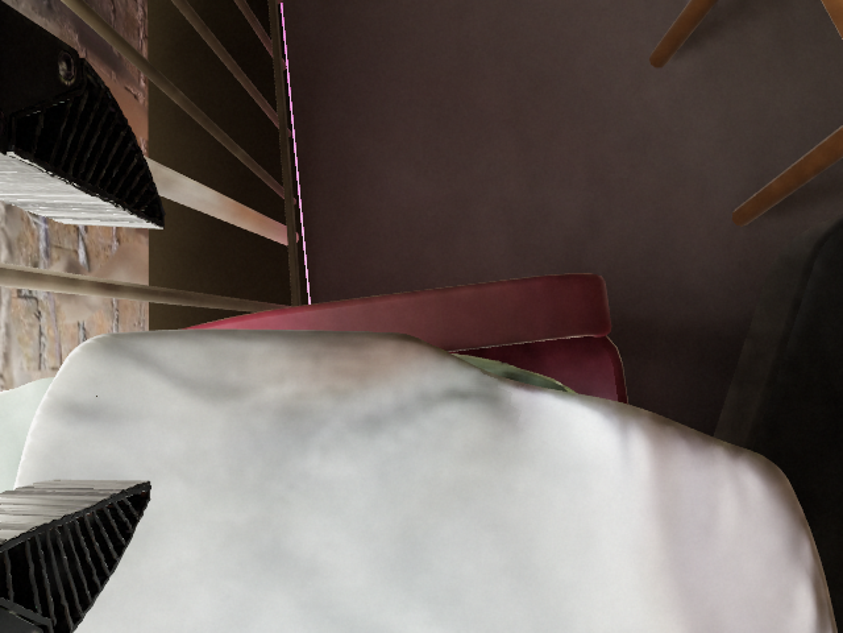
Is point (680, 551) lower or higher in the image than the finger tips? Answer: Lower
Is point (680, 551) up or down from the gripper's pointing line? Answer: down
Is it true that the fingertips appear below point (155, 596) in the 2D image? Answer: Nope
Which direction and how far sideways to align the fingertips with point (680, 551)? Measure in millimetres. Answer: right 145
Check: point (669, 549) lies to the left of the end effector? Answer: Nope
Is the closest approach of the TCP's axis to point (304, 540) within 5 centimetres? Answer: Nope
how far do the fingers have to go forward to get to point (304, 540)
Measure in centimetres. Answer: 3
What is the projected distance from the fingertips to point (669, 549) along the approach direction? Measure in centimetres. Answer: 3
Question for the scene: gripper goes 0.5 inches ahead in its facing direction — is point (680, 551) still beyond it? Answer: Yep
